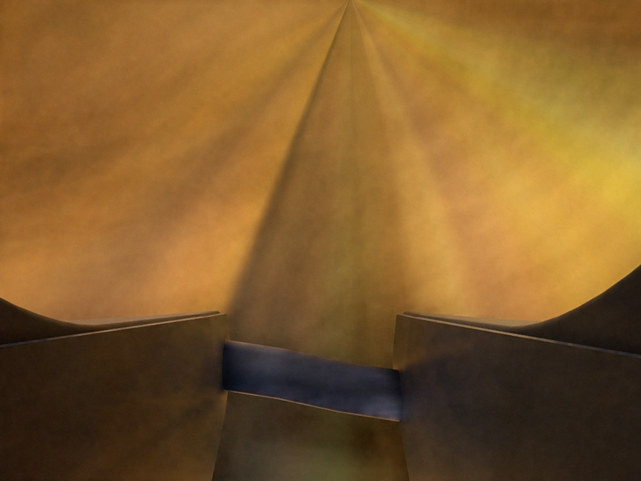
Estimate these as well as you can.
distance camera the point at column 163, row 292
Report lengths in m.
0.146 m.
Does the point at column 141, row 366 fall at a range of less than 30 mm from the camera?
No.
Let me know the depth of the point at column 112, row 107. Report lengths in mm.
153 mm.
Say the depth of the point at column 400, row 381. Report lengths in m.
0.112 m.
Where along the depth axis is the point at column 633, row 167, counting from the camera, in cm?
13.6 cm.
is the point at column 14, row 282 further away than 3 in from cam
Yes.
